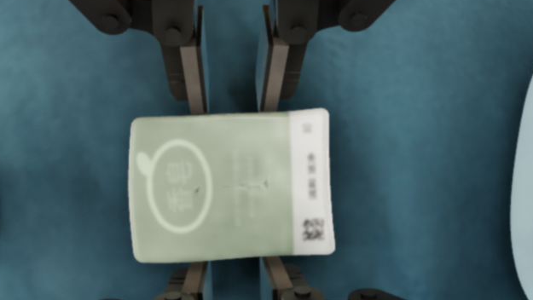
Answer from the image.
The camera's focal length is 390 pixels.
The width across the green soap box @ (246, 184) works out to 5.1cm.
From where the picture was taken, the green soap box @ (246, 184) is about 13.2cm away.
